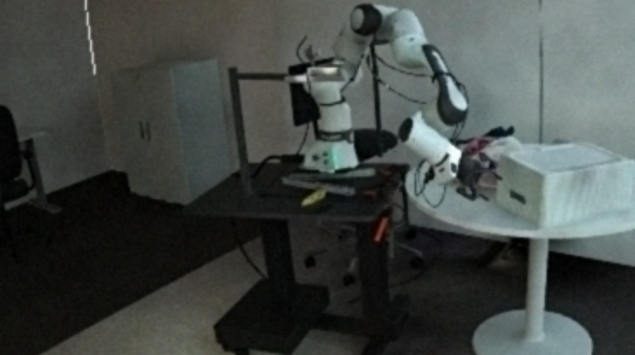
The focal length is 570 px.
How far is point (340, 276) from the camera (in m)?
3.08
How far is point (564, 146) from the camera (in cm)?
189.9
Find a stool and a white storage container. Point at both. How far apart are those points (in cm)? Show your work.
Stool: at (309, 262), depth: about 315.8 cm
White storage container: at (602, 189), depth: about 170.7 cm
Difference across the image: about 115.9 cm
Depth difference = 315.8 - 170.7 = 145.1 cm
Distance = sqrt(difference across the image^2 + depth difference^2) = sqrt(115.9^2 + 145.1^2) = 185.7 cm
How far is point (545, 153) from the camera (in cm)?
183.4
